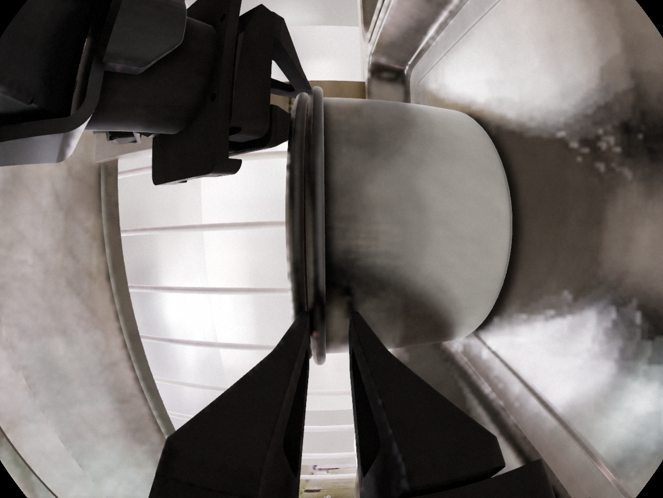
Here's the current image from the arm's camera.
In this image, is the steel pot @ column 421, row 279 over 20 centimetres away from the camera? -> no
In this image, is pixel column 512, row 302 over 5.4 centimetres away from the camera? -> yes
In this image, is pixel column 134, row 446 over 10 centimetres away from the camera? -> yes
